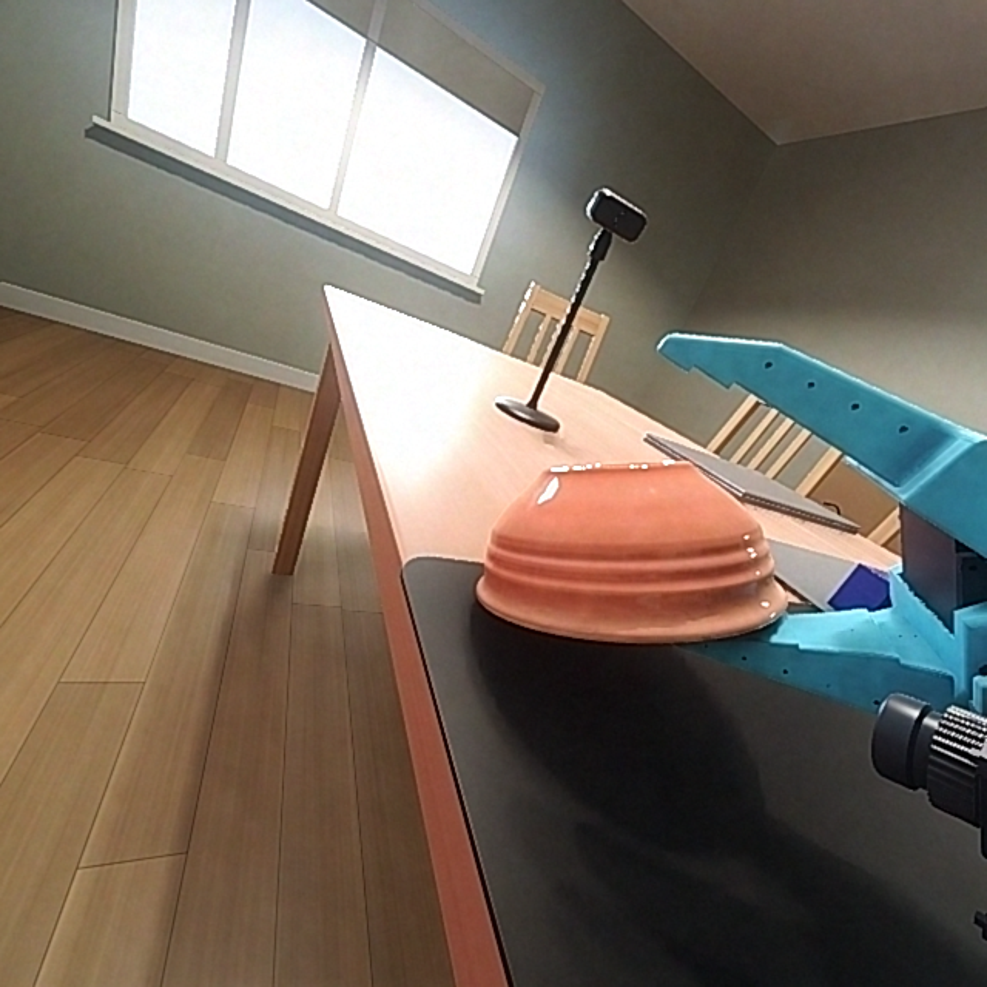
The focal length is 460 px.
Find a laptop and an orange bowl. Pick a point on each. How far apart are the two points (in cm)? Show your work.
Laptop: pixel (756, 495), depth ~ 60.1 cm
Orange bowl: pixel (657, 562), depth ~ 11.9 cm
Gap in the image plane ~ 30.4 cm
Depth gap = 60.1 - 11.9 = 48.2 cm
Distance = sqrt(gap in the image plane**2 + depth gap**2) = sqrt(30.4**2 + 48.2**2) = 57.0 cm
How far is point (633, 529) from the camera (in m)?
0.123
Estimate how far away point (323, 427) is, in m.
1.098
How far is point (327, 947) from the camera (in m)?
0.630
